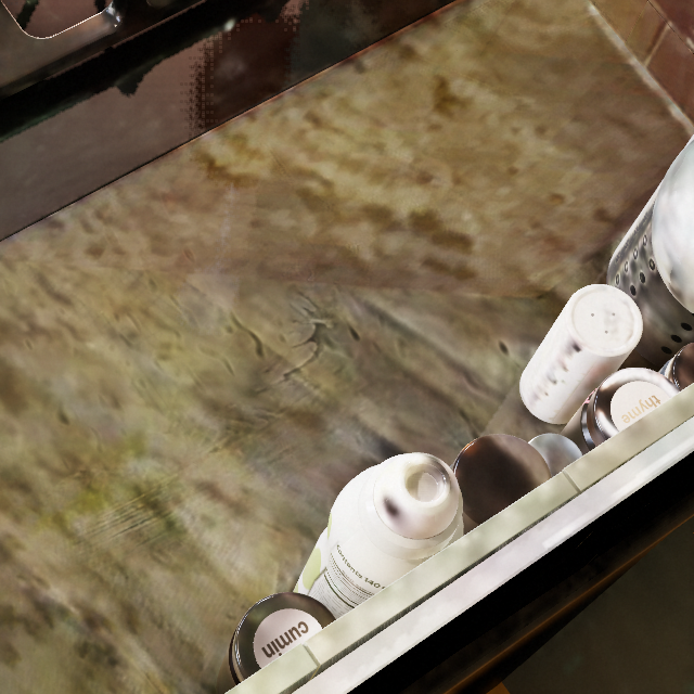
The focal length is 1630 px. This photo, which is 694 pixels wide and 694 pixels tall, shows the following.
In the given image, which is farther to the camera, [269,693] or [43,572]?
[43,572]

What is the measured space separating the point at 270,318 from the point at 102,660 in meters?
0.20

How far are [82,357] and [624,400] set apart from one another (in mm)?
269

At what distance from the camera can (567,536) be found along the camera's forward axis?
50.3 cm

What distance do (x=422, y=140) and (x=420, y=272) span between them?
0.08m

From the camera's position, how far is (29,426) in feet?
2.61

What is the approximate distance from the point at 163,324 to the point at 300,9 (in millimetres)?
209

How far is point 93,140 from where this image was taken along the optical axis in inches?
33.95

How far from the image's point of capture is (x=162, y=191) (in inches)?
33.81

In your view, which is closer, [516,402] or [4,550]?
[4,550]

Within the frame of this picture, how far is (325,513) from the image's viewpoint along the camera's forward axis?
80.1 centimetres

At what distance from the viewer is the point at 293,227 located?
86.2cm

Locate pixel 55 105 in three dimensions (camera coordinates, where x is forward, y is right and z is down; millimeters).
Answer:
(867, -155, -129)

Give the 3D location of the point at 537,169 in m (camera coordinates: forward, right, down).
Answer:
(0.900, 0.105, -0.098)

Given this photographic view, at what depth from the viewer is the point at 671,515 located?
0.83 m

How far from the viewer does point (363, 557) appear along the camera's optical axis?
2.061ft

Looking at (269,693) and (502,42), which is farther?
(502,42)
